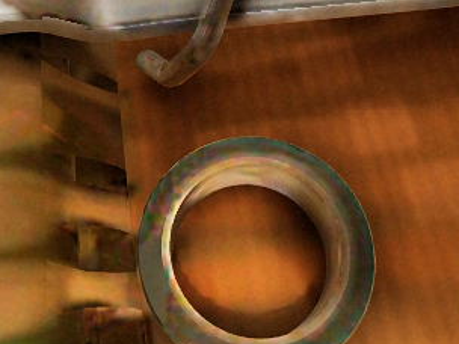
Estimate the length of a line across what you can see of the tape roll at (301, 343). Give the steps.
Real size: about 5.1 cm
Edge pixels: (135, 257), (375, 257)
Size in the image = 375 - 135 = 240 px
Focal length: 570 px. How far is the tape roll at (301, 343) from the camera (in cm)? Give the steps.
Distance from the camera = focal length * real size / size in the image = 570 * 5.1 / 240 = 12.1 cm
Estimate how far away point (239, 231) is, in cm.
14.0
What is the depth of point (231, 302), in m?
0.133
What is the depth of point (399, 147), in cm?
14.9
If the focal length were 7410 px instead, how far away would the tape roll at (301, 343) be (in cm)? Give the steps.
Distance from the camera = focal length * real size / size in the image = 7410 * 5.1 / 240 = 157.5 cm
